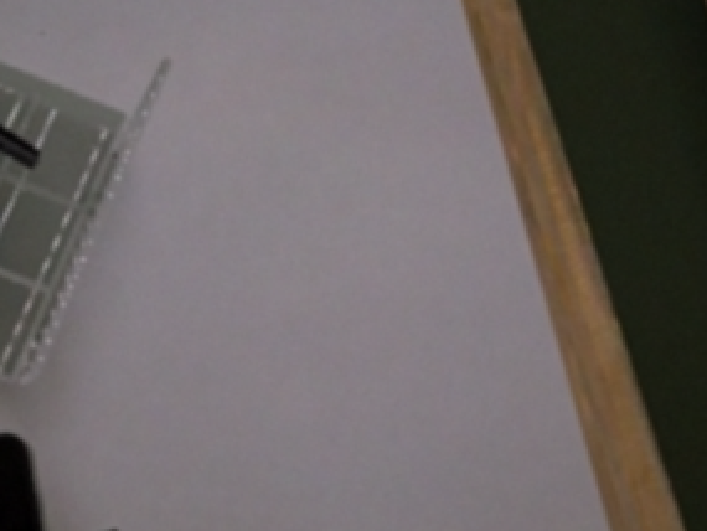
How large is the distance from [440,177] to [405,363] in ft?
0.440

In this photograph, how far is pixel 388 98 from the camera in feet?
2.577

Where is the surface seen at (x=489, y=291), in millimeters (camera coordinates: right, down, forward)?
(95, 18, 778)

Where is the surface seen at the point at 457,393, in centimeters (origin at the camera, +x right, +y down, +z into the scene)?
(7.0, 8.6, 76.0)

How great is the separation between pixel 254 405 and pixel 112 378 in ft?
0.306

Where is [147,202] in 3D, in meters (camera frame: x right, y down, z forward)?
(-0.138, -0.042, 0.733)

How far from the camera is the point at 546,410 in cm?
77.2

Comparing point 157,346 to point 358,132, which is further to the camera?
point 358,132

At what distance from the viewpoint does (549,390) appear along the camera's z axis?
2.543ft

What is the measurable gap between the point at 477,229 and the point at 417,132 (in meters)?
0.080

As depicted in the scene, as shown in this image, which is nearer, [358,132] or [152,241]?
[152,241]

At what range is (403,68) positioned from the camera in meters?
0.792

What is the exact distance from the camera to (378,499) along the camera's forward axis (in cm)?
73.5

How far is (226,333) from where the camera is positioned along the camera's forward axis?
28.75 inches

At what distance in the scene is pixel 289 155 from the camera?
76.1 centimetres

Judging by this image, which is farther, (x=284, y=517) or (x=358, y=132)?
(x=358, y=132)

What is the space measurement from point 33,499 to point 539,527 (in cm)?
36.9

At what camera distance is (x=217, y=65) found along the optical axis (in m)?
0.760

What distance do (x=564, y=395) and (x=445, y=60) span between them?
25.1 cm

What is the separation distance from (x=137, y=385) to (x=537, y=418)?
10.67 inches

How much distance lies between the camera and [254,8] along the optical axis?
774 millimetres
